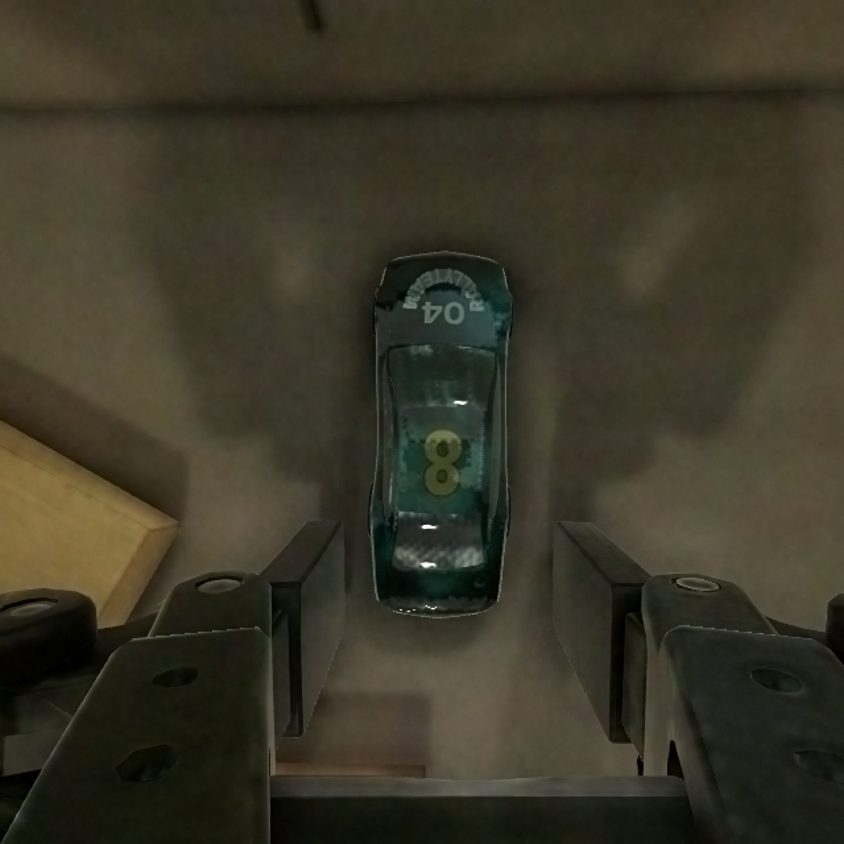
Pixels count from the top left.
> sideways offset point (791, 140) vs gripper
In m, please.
right by 0.075
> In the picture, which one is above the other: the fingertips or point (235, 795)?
the fingertips
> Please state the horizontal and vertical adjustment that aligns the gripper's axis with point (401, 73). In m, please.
left by 0.010; up by 0.100
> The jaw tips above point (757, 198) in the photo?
no
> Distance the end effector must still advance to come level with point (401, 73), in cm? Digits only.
1.3
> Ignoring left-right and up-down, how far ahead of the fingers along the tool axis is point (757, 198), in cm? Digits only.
1.8
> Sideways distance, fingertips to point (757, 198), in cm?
right by 6.7
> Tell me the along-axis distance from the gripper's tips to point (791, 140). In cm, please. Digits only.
2.0
